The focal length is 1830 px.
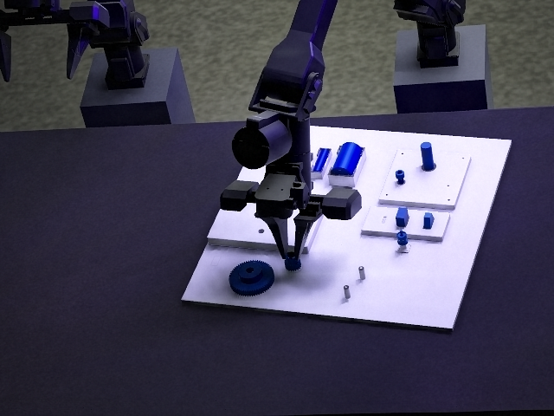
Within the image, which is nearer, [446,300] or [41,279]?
[446,300]

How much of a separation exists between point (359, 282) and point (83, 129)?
59.5 centimetres

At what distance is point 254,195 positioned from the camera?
2418 millimetres

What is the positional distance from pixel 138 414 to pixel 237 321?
198mm

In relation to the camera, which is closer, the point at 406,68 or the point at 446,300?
the point at 446,300

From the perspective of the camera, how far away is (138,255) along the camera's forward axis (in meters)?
2.608

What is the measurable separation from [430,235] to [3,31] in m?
0.651

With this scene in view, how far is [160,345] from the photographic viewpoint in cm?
246.6

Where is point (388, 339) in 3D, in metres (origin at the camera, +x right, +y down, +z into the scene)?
(0.146, 0.173, 2.406)

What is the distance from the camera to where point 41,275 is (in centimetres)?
261.0

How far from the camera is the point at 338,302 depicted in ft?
8.079

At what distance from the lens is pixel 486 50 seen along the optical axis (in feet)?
9.468

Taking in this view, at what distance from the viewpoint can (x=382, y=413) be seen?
2.314m

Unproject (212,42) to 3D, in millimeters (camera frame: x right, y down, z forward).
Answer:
(-157, -404, 4447)

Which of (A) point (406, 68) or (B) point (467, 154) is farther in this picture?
(A) point (406, 68)

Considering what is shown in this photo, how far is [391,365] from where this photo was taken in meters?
2.370

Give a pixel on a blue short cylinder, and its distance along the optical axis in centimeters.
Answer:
(424, 146), 259.8 centimeters

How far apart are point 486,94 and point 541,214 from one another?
1.070 ft

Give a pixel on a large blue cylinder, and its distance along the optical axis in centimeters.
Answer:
(351,154), 264.1 centimeters
